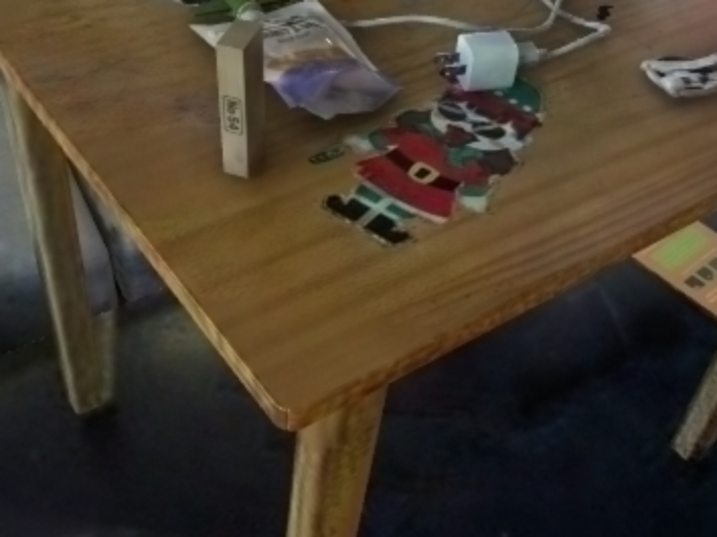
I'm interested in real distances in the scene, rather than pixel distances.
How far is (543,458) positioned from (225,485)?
349 mm

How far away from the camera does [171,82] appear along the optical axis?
0.542 meters

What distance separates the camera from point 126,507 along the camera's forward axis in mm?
939

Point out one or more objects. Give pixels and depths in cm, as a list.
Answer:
- packet (312, 59): 52.1 cm
- white charger cable (604, 29): 57.4 cm
- wooden block (240, 108): 45.7 cm
- white phone charger (485, 55): 53.6 cm

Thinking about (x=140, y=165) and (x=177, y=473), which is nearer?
(x=140, y=165)

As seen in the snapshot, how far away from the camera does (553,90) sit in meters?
0.561

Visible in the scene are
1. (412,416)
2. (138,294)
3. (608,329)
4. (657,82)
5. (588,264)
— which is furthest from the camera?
(138,294)

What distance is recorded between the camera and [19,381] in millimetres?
1044

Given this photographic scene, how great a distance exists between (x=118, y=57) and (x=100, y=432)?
21.89 inches

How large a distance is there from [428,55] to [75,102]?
0.208 meters

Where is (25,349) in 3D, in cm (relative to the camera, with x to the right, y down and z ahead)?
(-38.4, 9.4, 107.7)

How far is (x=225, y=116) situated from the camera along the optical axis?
463 mm

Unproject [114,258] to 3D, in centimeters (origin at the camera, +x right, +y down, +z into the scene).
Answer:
(-35.2, -1.3, 135.6)

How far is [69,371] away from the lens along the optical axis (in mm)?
967

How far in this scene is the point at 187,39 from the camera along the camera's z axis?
22.56 inches

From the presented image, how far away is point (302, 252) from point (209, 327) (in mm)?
61

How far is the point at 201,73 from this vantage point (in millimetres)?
549

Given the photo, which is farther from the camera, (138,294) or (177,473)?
(138,294)
